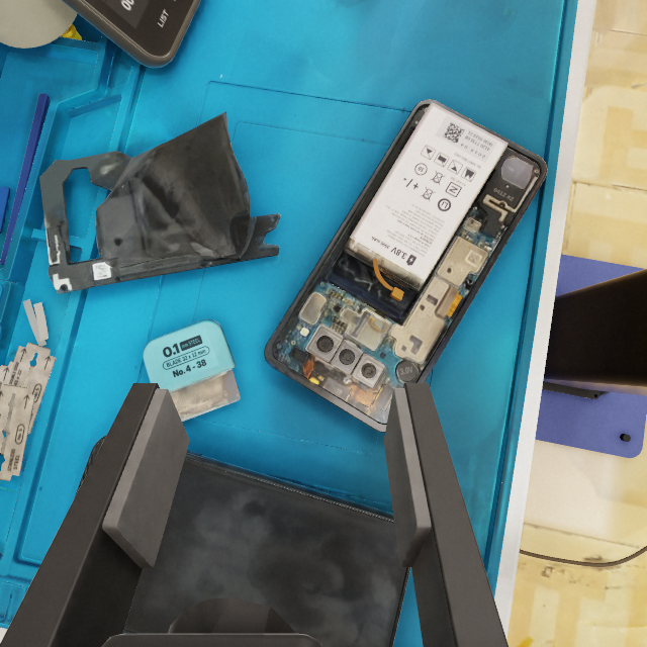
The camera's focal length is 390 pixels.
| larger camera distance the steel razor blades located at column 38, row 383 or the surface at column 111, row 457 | the steel razor blades located at column 38, row 383 |
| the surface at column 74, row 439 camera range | 187 mm |
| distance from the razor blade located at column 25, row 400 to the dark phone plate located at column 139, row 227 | 97 mm |
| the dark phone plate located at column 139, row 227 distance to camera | 188 mm |
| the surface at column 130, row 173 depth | 188 mm |
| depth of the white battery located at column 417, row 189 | 181 mm |
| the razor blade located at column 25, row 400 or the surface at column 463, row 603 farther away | the razor blade located at column 25, row 400 |
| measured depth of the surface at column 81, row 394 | 189 mm |
